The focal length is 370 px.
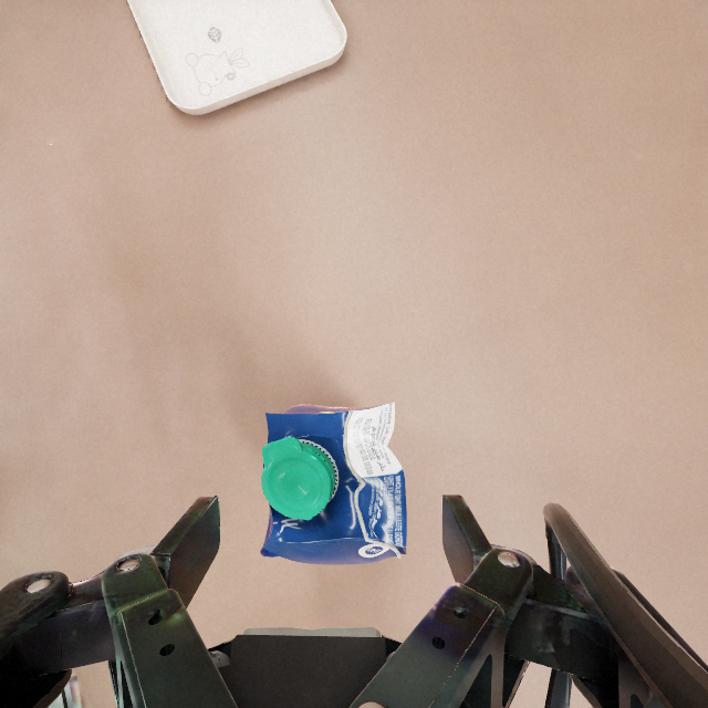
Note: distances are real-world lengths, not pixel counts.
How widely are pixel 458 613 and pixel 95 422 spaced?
408mm

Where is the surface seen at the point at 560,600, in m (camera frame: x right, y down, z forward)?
(0.050, 0.060, 0.091)

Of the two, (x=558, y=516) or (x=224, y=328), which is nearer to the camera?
(x=558, y=516)

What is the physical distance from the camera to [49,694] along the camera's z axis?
88 millimetres

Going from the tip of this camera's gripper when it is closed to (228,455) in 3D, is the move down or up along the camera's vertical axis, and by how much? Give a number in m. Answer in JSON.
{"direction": "down", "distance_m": 0.035}

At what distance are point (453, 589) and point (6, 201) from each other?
57.7 cm

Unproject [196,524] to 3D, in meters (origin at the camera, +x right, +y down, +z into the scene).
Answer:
(-0.052, 0.056, 0.123)

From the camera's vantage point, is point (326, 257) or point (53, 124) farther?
point (53, 124)

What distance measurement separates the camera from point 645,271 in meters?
0.396

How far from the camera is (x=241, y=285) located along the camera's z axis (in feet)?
1.305

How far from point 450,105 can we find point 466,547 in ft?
1.581

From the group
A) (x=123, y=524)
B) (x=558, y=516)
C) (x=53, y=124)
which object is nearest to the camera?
(x=558, y=516)

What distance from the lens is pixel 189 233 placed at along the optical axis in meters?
0.409

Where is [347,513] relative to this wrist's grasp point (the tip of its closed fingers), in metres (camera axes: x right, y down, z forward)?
(0.005, 0.006, 0.007)

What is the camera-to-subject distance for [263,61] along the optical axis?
0.446 meters

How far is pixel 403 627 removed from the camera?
0.337 meters

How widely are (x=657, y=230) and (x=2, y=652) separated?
55.3cm

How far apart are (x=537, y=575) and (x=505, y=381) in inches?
11.68

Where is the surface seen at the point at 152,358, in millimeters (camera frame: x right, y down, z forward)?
(-208, 5, 384)

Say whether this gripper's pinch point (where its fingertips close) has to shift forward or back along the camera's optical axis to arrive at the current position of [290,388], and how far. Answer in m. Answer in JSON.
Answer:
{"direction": "forward", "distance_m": 0.221}

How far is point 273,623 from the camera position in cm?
33.8

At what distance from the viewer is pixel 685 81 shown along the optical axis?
438 mm

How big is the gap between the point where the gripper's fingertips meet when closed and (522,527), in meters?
0.274

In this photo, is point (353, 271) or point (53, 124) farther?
point (53, 124)

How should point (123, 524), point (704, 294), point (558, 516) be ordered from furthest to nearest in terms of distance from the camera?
point (704, 294), point (123, 524), point (558, 516)

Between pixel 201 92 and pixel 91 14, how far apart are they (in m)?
0.189

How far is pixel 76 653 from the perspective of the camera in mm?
91
